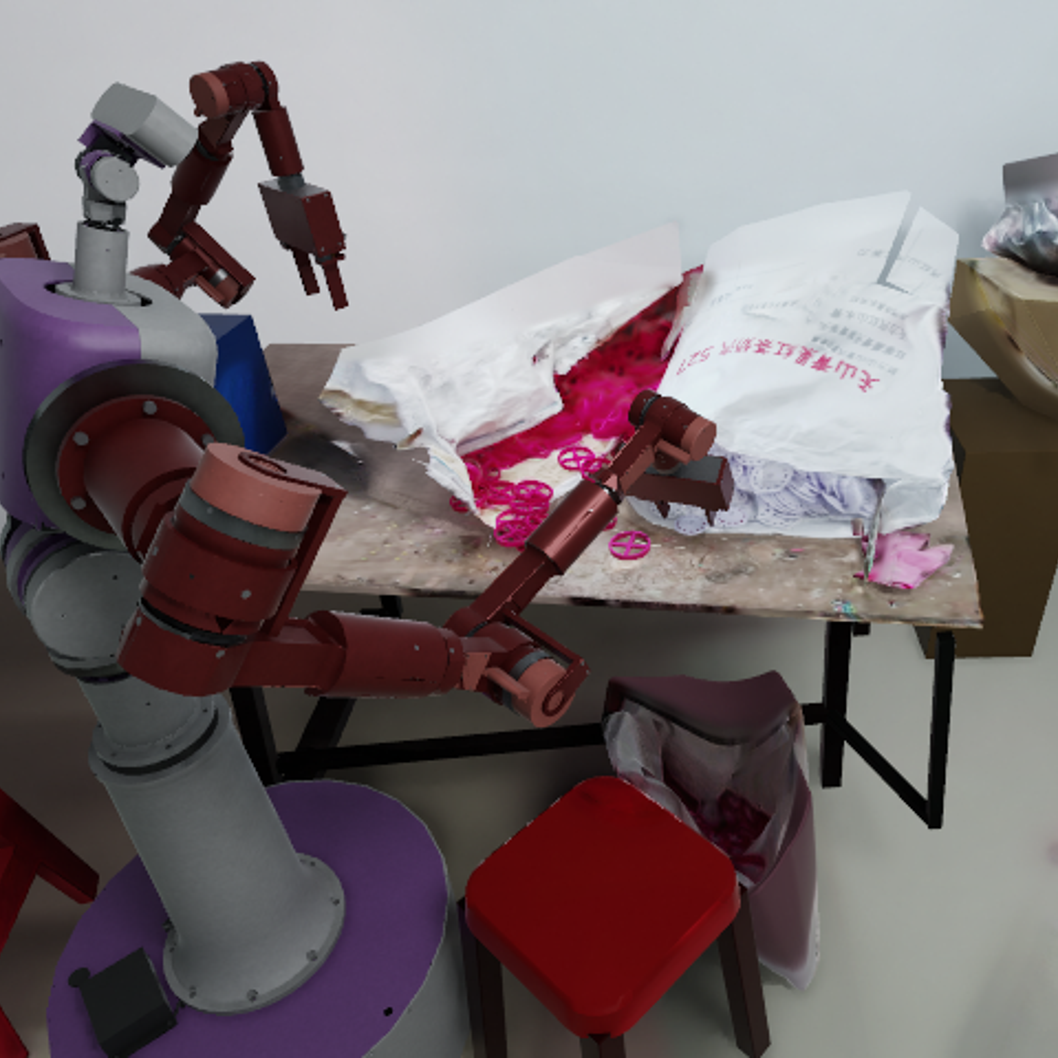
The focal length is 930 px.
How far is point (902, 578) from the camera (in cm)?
130.2
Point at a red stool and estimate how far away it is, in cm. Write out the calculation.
Position in the image: (618, 878)
Edge pixels: (459, 916), (751, 916)
Span in the image = 751 − 459 = 292 px
Actual span ≈ 39.3 cm
Depth = focal length × actual span ÷ span in the image = 930 × 39.3 ÷ 292 = 125.2 cm
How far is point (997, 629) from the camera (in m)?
2.148
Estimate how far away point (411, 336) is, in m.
1.585
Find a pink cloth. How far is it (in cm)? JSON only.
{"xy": [898, 558], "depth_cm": 132.9}
